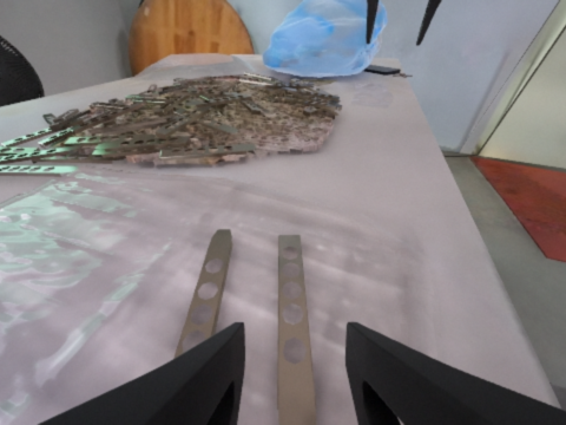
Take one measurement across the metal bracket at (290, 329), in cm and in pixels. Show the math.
Actual size ≈ 1.6 cm
Opposite edges: (278, 329), (308, 329)
Size in pixels = 308 − 278 = 30 px
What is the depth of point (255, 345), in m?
0.126
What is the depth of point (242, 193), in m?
0.239
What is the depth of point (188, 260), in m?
0.171
